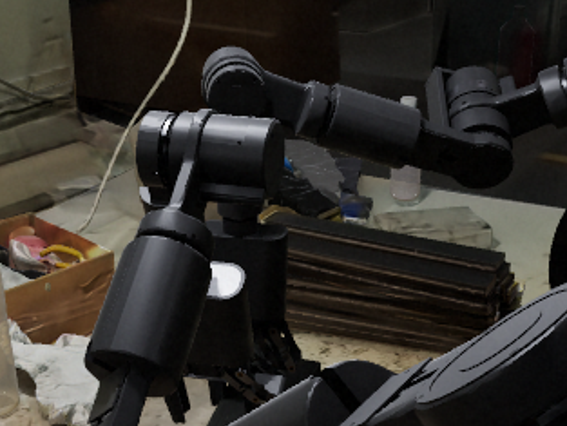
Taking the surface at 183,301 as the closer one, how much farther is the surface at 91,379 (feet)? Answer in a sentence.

My estimate is 2.2 ft.

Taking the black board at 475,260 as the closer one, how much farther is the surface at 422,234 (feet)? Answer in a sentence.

My estimate is 1.2 ft.

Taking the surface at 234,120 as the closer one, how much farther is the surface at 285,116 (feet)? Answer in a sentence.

My estimate is 0.9 ft.

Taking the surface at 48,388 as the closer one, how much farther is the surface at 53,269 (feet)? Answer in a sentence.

My estimate is 0.8 ft.

